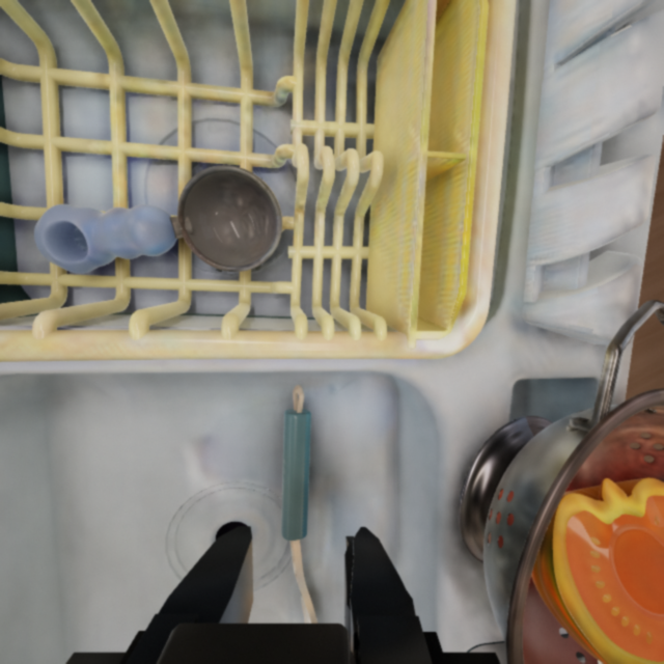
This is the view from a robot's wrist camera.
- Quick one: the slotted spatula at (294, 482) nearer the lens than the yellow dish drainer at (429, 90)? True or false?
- False.
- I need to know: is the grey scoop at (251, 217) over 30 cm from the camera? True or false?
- False.
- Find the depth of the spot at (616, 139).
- 12.0 cm.
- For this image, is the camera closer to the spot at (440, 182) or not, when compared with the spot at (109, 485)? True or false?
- True.
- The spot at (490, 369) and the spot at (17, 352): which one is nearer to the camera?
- The spot at (17, 352).
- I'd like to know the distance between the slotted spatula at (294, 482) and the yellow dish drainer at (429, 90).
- 16.1 cm.
